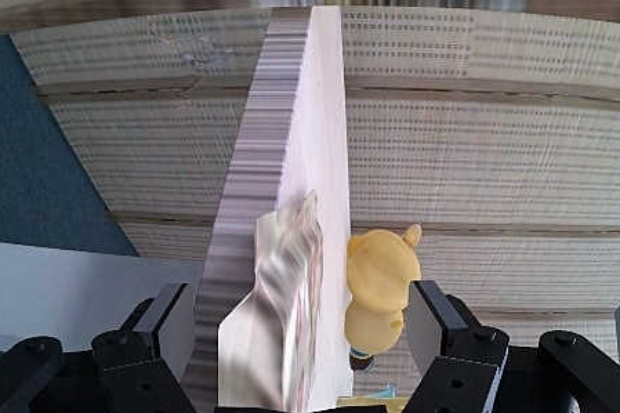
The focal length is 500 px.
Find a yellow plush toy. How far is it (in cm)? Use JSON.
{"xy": [373, 267], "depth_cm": 69.7}
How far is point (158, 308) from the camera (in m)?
0.13
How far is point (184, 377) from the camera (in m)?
0.16
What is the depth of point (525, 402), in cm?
9.9
